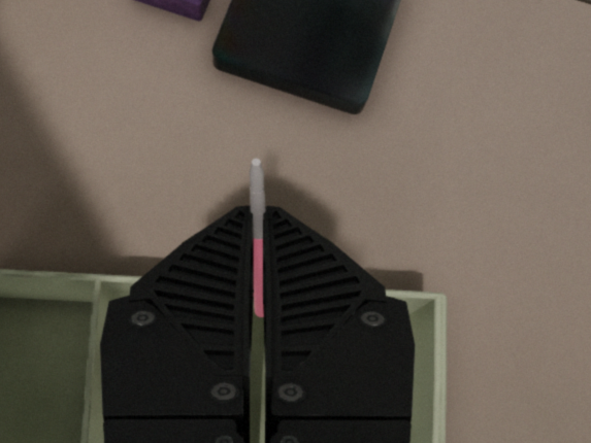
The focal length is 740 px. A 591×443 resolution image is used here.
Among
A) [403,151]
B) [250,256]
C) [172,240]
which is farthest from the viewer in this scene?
[403,151]

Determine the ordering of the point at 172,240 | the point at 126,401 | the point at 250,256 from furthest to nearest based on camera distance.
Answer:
the point at 172,240 > the point at 250,256 > the point at 126,401

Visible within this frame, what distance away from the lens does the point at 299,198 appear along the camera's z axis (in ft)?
1.304

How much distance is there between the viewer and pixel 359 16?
41.1 centimetres

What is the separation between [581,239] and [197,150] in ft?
0.693

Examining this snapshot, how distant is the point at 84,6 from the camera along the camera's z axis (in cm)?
41.7

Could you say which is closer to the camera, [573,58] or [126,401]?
[126,401]

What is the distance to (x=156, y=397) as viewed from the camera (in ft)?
0.425

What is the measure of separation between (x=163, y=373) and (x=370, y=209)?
27.4cm

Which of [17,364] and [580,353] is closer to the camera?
[17,364]

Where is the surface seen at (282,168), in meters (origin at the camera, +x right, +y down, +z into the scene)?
(-0.007, -0.029, 0.401)

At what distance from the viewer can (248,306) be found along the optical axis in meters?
0.154

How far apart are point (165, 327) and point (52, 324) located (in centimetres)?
23.9

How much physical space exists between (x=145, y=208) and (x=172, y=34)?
103mm

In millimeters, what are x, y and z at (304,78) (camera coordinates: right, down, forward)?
(5, -76, 398)

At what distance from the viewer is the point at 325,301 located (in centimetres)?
15.8

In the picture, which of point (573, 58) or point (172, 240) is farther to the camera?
point (573, 58)

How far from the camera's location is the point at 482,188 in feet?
1.339

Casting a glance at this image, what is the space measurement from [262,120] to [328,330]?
271 millimetres

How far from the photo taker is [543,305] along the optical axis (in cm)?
39.3

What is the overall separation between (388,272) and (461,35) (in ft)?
0.485

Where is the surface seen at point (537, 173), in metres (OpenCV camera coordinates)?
(0.132, -0.026, 0.413)

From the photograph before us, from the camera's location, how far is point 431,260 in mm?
395
